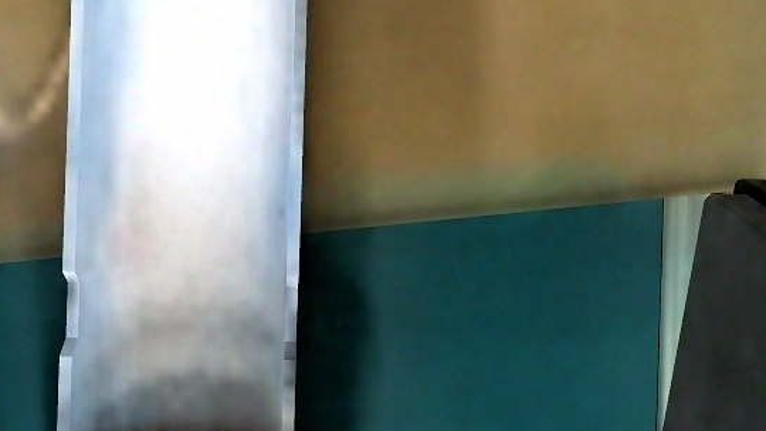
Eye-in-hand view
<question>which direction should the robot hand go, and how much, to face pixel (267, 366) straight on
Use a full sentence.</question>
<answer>The alignment correction needed for pixel (267, 366) in the tool frame is 0.9 cm left and 3.2 cm down.</answer>
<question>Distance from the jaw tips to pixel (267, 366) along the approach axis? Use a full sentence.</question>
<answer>Measured along the approach axis, the fingertips are short of pixel (267, 366) by 4.3 cm.</answer>
